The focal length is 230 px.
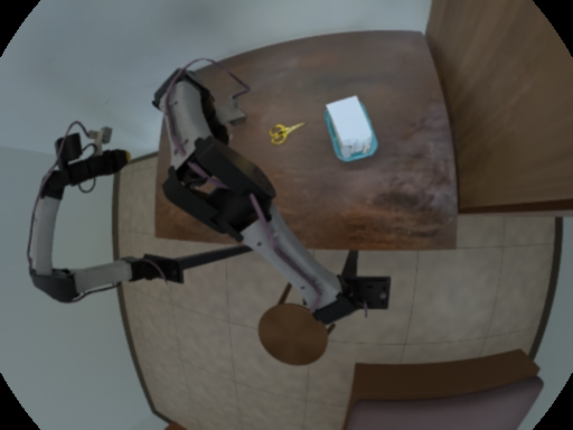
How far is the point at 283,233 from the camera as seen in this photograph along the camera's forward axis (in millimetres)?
310

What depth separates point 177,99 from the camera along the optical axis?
0.283 metres

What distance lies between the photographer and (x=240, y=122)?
523 millimetres

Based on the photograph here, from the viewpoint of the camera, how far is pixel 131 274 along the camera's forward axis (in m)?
0.547

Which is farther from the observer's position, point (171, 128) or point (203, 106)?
point (203, 106)

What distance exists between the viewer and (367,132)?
392 millimetres

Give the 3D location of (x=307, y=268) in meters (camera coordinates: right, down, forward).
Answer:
(0.031, 0.079, 0.328)

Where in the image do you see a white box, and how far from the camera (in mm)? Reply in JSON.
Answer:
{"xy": [353, 129], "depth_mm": 401}

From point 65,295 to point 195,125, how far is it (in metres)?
0.514

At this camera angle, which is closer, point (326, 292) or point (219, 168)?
point (219, 168)

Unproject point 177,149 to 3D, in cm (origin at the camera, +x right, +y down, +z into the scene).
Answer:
(-13.1, -7.9, 24.2)

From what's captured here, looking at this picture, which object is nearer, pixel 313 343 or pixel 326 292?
pixel 326 292

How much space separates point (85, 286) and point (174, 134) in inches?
19.73

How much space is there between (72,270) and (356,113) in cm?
78.1

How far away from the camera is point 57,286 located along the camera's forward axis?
30.7cm

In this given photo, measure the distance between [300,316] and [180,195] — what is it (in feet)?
2.541

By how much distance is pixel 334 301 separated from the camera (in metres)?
0.355

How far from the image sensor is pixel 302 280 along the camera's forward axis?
1.099 feet
